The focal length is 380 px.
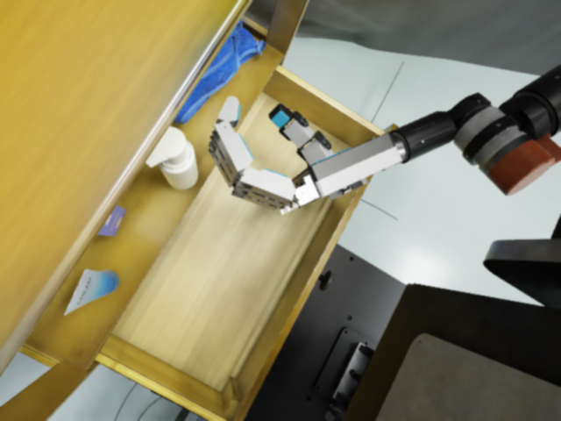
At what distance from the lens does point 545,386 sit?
0.588 ft

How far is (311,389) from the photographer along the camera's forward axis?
0.931 meters

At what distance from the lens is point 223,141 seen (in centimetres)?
40.4

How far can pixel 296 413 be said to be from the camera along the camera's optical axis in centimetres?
92.0

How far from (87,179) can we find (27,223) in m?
0.035

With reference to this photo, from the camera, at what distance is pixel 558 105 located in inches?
18.71

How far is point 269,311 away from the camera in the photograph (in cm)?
70.0

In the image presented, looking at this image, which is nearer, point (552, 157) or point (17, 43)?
point (17, 43)

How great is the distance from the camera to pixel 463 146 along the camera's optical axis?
0.515m

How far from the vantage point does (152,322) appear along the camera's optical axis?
2.170 ft

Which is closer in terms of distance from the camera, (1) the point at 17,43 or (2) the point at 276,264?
(1) the point at 17,43

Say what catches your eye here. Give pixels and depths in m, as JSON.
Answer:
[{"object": "white pump bottle", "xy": [188, 172], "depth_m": 0.468}]

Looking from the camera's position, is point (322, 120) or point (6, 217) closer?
point (6, 217)

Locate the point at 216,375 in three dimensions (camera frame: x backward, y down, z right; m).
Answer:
(-0.672, 0.292, -0.112)

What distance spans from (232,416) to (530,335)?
0.494 m

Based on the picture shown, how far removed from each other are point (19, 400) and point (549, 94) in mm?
700

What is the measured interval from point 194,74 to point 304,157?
36.0 centimetres

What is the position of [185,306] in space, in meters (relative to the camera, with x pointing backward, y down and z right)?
(-0.674, 0.170, -0.169)
